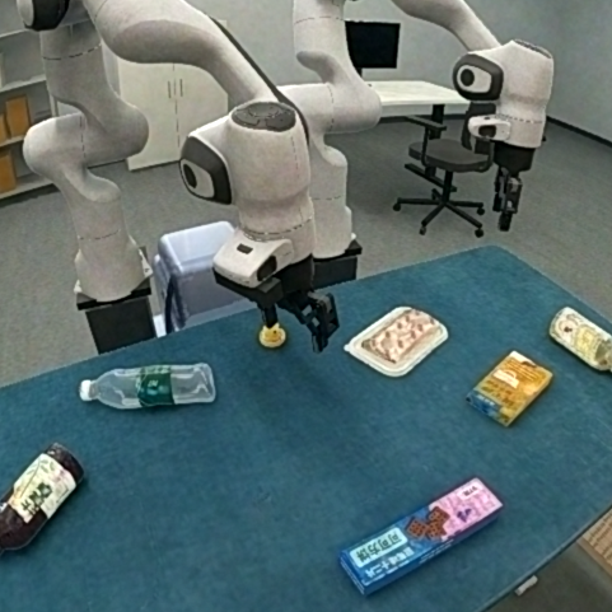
<question>How much further away from here is the pale yellow drink bottle at (564, 327) than the point at (173, 566)? Give it in mm. Just the number.</question>
<answer>307</answer>
<question>nearer the camera? the clear water bottle at (186, 377) or the dark brown bottle at (10, 524)</question>
<answer>dark brown bottle</answer>
<question>What's the distance between the dark brown bottle at (10, 524) and the clear water bottle at (186, 377)? Give it in mm. Just the number.</question>
<answer>348</answer>
<question>How far off is the point at (88, 87) from whoever took this picture? Give it in mm. Just the number.</question>
<answer>746</answer>
